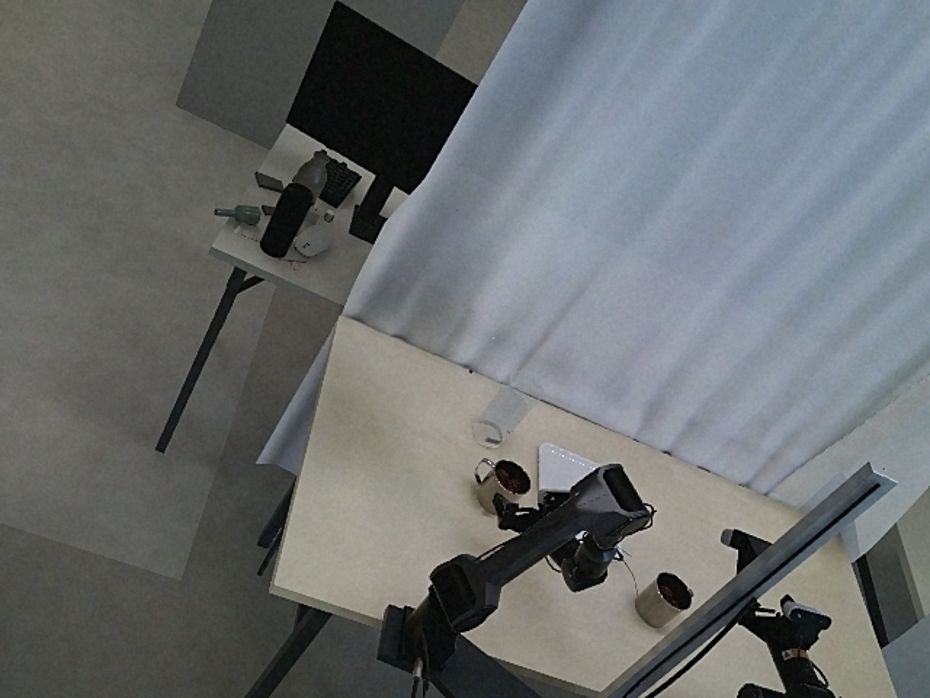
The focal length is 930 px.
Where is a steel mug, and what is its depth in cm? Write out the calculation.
Location: (484, 500)
Edges: (478, 487), (530, 487)
Apparent span = 530 − 478 = 52 px
Physical span ≈ 10.2 cm
Distance from the camera = focal length × physical span ÷ apparent span = 930 × 10.2 ÷ 52 = 182.4 cm
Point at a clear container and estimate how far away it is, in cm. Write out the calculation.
Location: (525, 384)
Edges: (477, 440), (535, 375)
Apparent span = √((535 − 477)² + (440 − 375)²) = 87 px
Physical span ≈ 18.4 cm
Distance from the camera = focal length × physical span ÷ apparent span = 930 × 18.4 ÷ 87 = 196.7 cm
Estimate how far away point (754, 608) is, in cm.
160.1
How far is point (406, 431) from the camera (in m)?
1.861
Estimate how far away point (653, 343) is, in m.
2.042
